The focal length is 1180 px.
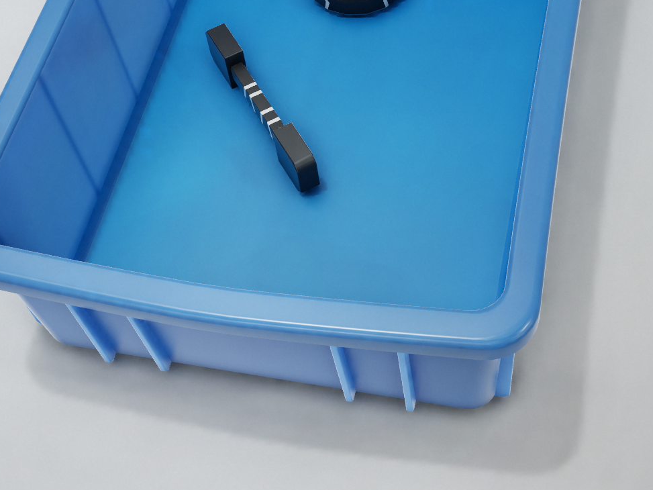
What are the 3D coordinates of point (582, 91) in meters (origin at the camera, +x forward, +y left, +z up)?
(0.449, -0.097, 0.058)

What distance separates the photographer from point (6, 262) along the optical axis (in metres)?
0.341

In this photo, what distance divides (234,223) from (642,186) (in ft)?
0.482

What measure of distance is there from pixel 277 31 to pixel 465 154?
0.098 metres

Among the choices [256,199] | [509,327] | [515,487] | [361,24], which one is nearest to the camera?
[509,327]

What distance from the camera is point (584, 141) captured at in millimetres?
436

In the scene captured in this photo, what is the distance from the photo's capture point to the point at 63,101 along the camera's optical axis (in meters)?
0.401

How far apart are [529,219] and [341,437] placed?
0.099 metres

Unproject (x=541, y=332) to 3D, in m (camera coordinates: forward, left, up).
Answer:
(0.394, -0.072, -0.029)

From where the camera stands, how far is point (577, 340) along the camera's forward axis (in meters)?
0.391

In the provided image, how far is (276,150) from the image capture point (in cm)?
44.2

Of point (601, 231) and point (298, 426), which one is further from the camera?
point (601, 231)

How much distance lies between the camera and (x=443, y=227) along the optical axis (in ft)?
1.365

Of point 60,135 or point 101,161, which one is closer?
point 60,135

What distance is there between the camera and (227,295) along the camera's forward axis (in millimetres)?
328

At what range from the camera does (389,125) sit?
444 millimetres

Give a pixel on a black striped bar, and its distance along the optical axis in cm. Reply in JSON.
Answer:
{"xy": [300, 170], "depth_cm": 41.7}

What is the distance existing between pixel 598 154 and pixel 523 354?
0.288 ft
